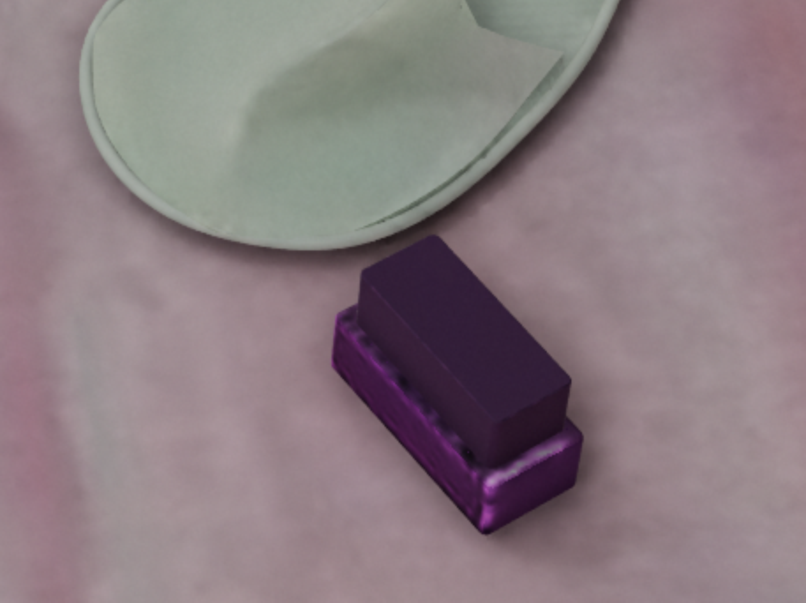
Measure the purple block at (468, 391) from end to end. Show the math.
Physical size: about 7.3 cm
Endpoints: (361, 271), (559, 493)
Size in pixels = sqrt((559 - 361)^2 + (493 - 271)^2) = 297 px
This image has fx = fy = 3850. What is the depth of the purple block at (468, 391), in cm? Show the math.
Distance = focal length * physical size / size in pixels = 3850 * 7.3 / 297 = 94.6 cm
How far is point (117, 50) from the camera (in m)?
1.024
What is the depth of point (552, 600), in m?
0.935
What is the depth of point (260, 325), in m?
0.981
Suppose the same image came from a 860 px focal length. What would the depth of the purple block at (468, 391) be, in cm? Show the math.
Distance = focal length * physical size / size in pixels = 860 * 7.3 / 297 = 21.1 cm
